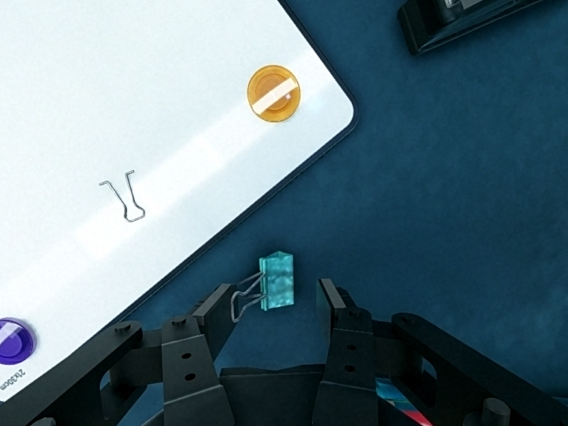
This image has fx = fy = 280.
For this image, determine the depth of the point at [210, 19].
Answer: Approximately 6.3 in.
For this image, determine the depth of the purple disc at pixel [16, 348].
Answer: Approximately 6.8 in.
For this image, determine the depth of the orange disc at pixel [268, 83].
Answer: Approximately 6.2 in.
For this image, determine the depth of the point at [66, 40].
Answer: Approximately 6.2 in.
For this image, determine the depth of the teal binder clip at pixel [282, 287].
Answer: Approximately 6.7 in.
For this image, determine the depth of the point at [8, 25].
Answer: Approximately 6.1 in.
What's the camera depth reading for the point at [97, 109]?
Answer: Approximately 6.4 in.
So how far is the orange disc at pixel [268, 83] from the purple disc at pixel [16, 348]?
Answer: Approximately 8.7 in.
